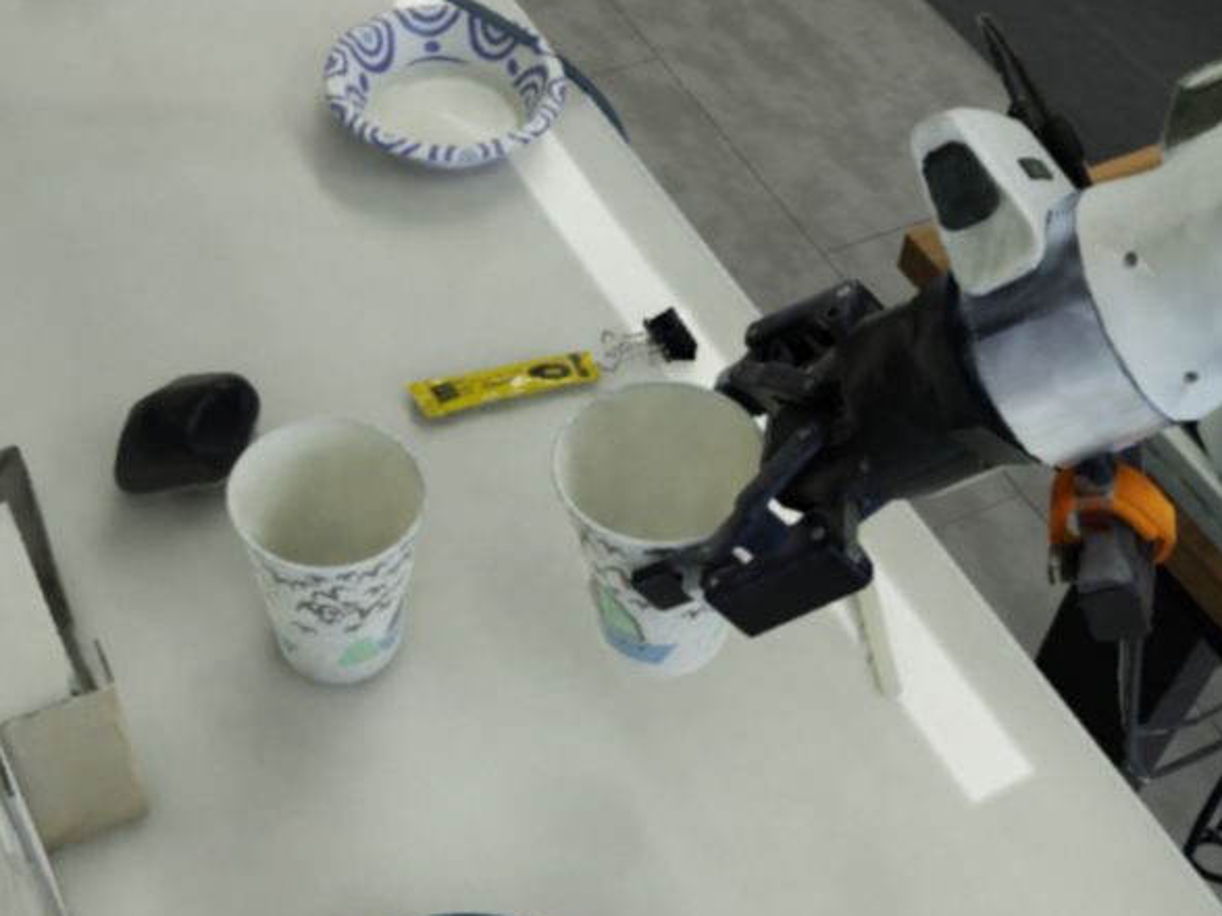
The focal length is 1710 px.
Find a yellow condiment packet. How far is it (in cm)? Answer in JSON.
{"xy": [448, 390], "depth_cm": 94.6}
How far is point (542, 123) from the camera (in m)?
1.05
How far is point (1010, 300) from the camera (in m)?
0.57
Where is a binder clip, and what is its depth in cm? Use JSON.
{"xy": [681, 346], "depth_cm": 97.7}
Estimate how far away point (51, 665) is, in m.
0.71
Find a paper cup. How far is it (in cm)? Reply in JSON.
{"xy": [352, 544], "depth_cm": 84.2}
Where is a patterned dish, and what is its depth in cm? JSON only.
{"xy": [473, 90], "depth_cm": 111.9}
